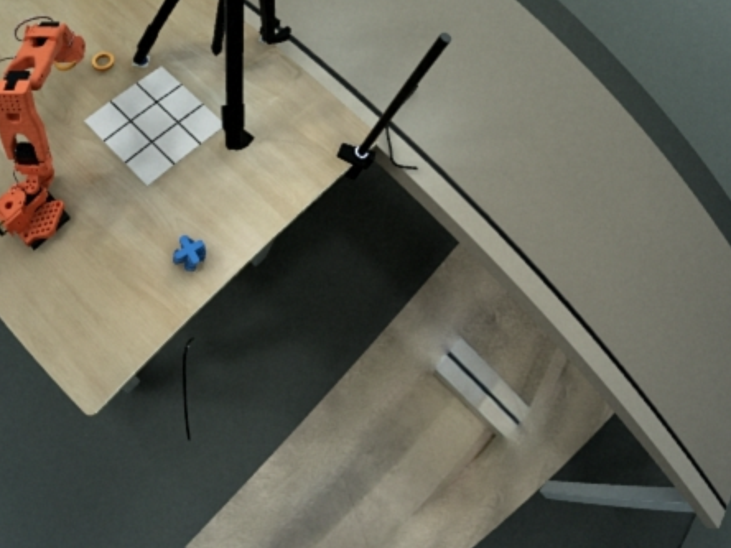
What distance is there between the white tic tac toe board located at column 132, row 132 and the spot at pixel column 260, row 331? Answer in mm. 838 millimetres
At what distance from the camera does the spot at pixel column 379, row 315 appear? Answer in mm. 1668 millimetres
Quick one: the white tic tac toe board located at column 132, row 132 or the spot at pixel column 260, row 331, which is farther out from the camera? the spot at pixel column 260, row 331
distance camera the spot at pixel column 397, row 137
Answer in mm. 1014 millimetres
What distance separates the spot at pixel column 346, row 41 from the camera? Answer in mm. 1049 millimetres
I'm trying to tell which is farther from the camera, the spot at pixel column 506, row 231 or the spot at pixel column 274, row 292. the spot at pixel column 274, row 292
